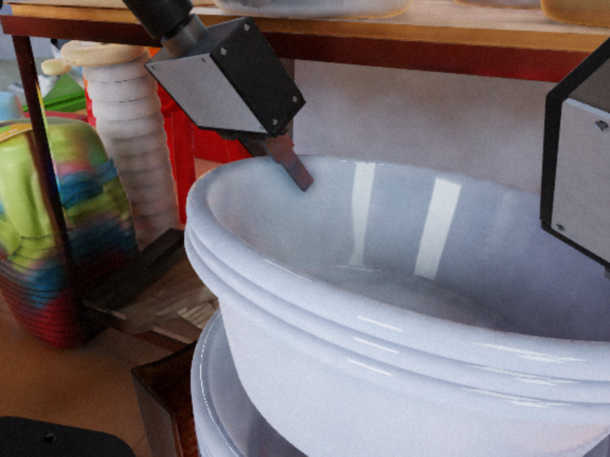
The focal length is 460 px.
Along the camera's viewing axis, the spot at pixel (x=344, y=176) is 0.505 m out.
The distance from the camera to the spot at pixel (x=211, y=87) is 0.371 m.
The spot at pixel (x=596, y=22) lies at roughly 0.517 m from the camera.
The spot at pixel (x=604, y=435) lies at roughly 0.259 m from the camera.
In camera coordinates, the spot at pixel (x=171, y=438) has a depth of 0.409 m.
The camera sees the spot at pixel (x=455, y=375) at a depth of 0.192 m.
